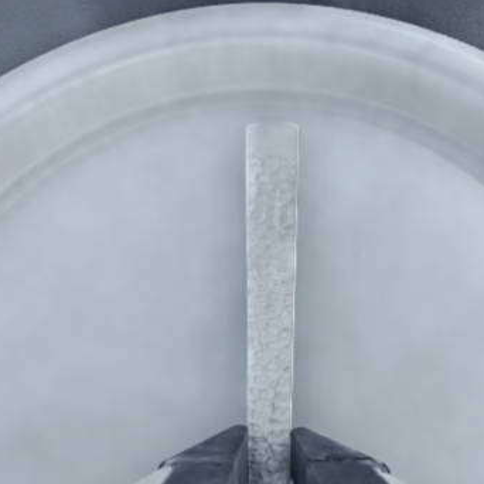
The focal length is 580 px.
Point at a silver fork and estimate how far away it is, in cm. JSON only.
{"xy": [262, 360], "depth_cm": 13.6}
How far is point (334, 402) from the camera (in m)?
0.15
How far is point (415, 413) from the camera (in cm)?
15.2
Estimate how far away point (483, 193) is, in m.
0.18
